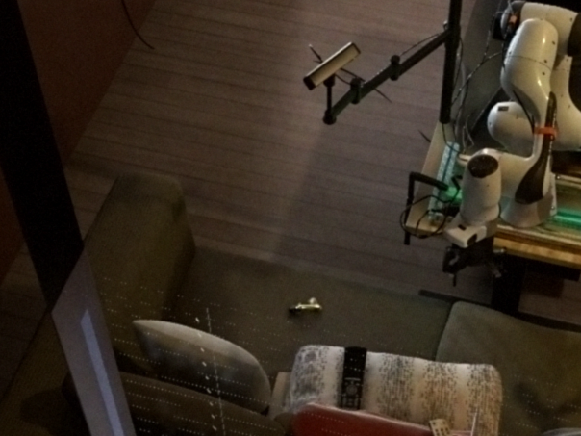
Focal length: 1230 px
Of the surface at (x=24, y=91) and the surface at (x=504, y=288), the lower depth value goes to the surface at (x=24, y=91).
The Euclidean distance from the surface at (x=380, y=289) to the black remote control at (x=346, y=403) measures 2 ft.
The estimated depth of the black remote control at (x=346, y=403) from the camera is 11 ft.
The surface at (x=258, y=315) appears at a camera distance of 12 ft.
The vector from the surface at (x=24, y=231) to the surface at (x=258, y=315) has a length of 7 ft.
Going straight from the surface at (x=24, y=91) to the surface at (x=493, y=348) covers 7 ft.
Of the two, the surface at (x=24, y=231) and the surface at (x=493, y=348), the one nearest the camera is the surface at (x=24, y=231).
